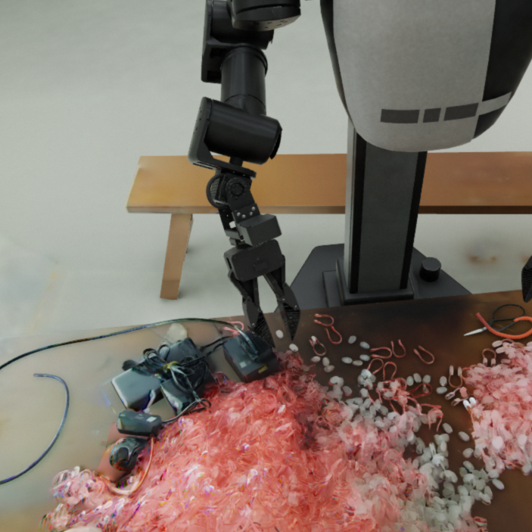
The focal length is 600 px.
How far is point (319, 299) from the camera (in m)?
1.643
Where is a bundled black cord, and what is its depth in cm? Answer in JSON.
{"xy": [166, 365], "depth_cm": 101.1}
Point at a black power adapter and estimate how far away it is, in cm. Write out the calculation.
Position in the image: (136, 424)
Opposite edges: (117, 420), (161, 427)
Size in pixels = √((161 - 117)² + (427 - 420)²) = 45 px
Actual size ≈ 7.1 cm
Distance = focal length × actual size / size in pixels = 600 × 7.1 / 45 = 94.7 cm
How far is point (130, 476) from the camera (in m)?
0.922
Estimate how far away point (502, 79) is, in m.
0.804
